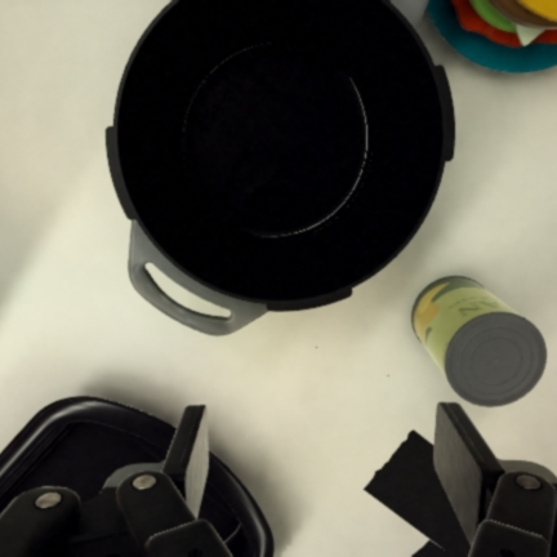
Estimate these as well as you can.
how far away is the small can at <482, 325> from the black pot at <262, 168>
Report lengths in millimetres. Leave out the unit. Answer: 125
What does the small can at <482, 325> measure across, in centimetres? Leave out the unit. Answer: 4.0
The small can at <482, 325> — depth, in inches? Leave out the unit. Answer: 9.2
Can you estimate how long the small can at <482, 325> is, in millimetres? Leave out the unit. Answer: 73
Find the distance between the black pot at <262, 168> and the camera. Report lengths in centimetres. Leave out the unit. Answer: 26.9
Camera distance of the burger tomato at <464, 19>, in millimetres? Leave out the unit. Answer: 242
